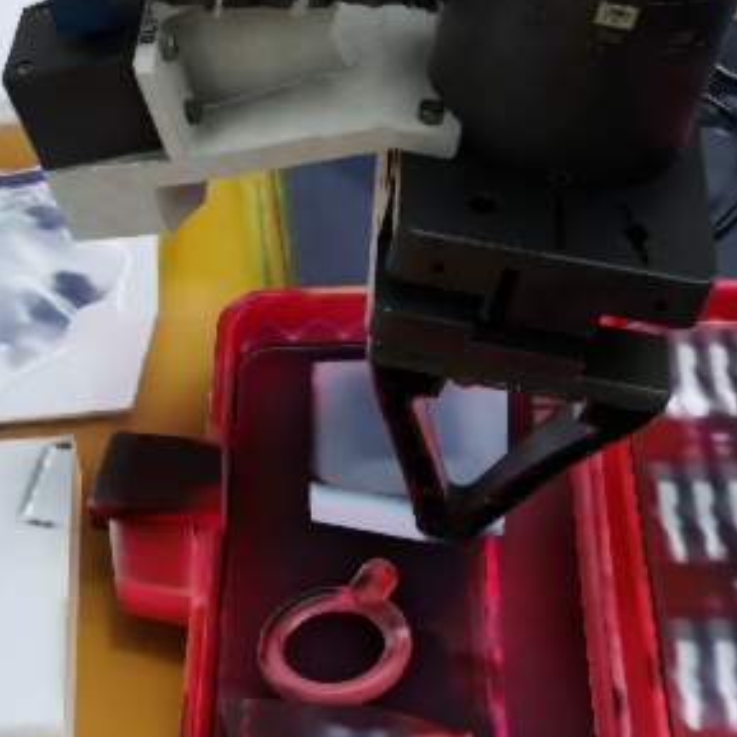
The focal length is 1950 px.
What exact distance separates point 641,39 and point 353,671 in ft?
0.54

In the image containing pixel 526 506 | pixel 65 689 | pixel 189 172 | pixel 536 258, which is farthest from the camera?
pixel 526 506

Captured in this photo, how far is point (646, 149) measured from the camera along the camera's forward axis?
0.39 meters

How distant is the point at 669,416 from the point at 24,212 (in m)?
0.20

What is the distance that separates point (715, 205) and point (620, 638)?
0.588 ft

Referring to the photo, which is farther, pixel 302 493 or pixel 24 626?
pixel 302 493

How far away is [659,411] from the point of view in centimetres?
40.1

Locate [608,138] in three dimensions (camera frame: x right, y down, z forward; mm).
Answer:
(47, -45, 387)

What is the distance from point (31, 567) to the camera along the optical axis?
462 millimetres

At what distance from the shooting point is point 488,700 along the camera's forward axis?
44.2 cm

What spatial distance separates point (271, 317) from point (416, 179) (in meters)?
0.14

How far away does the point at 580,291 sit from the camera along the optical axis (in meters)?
0.38

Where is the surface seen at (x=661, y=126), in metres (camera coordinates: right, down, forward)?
(0.058, -0.048, 0.390)

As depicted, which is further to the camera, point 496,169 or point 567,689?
point 567,689

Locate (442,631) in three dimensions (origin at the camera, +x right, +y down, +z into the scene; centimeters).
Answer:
(1.7, 6.2, 45.7)

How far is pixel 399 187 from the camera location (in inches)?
15.18

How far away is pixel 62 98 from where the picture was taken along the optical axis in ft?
1.31

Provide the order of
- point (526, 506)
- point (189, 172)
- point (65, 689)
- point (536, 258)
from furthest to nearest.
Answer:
point (526, 506)
point (65, 689)
point (189, 172)
point (536, 258)

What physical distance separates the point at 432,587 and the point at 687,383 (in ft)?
0.30

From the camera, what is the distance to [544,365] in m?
0.39

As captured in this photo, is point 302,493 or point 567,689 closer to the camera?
point 567,689

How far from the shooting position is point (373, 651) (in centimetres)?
45.4

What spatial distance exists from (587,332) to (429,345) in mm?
32
